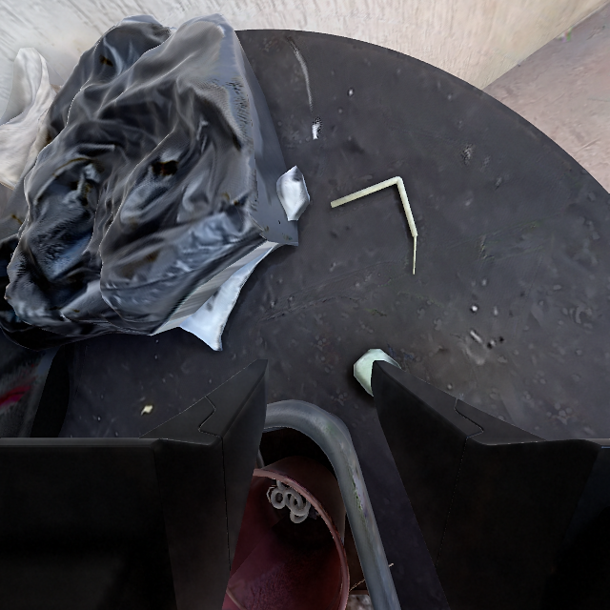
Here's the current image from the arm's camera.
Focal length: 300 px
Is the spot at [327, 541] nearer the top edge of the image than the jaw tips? Nope.
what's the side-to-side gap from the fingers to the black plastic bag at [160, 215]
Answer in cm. Left by 10.1 cm.
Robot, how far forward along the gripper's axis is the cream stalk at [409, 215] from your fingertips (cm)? ~15.9 cm.
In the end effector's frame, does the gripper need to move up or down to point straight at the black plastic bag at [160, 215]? Up.
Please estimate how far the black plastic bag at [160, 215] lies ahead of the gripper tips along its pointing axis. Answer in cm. ~12.2 cm.
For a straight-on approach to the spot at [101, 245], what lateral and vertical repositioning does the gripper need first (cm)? Left by 15.6 cm, up by 3.2 cm.
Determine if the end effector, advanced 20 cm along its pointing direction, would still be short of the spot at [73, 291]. Nope.
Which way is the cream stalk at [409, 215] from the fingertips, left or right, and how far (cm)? Right by 8.7 cm.
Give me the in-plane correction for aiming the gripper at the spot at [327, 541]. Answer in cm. Right by 1.5 cm, down by 19.1 cm.
